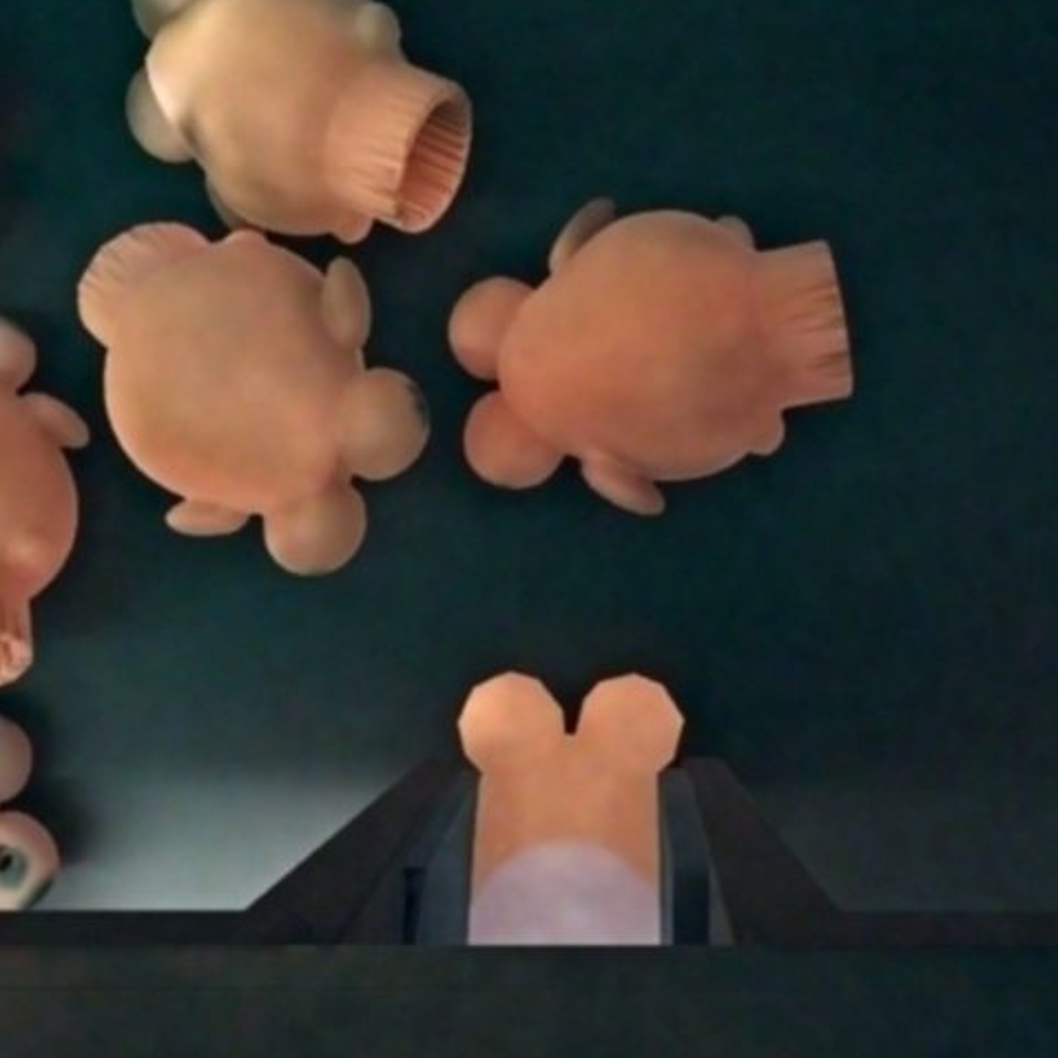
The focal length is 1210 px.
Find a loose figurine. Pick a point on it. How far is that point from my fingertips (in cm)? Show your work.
Where the fingertips would meet: pixel (571, 896), depth ≈ 13.4 cm
Loose figurine: pixel (220, 91), depth ≈ 13.0 cm
Forward = object depth − fingertip depth = 13.0 − 13.4 = -0.4 cm
Right of the fingertips ≈ -3.8 cm
Down from the fingertips ≈ -8.8 cm
Straight-line distance = √(forward² + right² + down²) = √((-0.4)² + (-3.8)² + (-8.8)²) = 9.6 cm
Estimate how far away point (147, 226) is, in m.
0.141
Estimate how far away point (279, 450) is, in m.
0.127
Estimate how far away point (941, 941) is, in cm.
6.6
